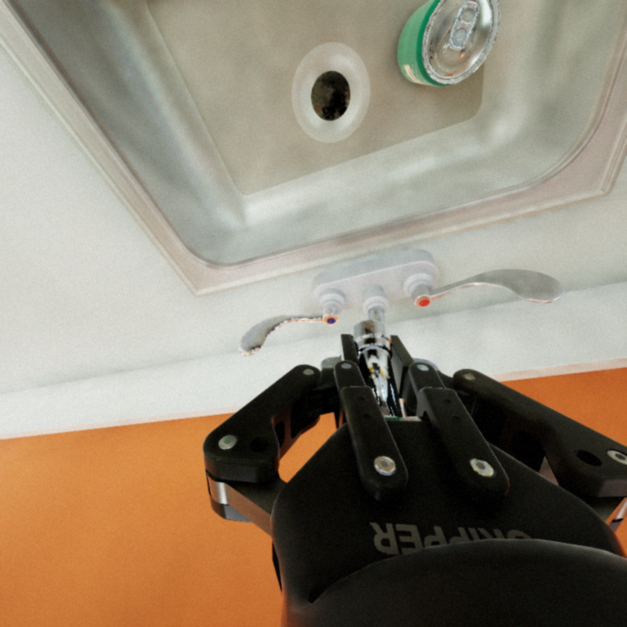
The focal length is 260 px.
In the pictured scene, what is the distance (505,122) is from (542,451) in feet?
1.193

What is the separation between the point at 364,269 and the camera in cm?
31.0

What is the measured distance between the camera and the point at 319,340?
410 mm

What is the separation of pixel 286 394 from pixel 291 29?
0.364 meters

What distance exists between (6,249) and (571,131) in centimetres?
64.1

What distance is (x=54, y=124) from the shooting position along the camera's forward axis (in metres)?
0.242

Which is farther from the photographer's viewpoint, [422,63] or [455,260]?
[455,260]

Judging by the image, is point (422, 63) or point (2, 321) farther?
point (2, 321)

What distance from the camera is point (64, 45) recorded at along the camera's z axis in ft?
0.734

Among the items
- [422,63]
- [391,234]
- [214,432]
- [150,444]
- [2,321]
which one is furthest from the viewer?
[2,321]

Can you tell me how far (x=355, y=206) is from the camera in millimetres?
342

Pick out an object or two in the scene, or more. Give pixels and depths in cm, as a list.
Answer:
- faucet handle (253, 342): 28.9 cm
- green soda can (455, 29): 19.5 cm

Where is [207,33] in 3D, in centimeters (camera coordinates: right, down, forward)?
(-11.0, -29.2, 27.5)

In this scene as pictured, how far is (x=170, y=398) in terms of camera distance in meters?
0.423

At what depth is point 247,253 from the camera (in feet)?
1.144

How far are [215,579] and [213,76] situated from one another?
1.721 feet

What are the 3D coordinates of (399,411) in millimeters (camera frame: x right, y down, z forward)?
(42, 48, 128)

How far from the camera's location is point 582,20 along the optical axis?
0.212 metres
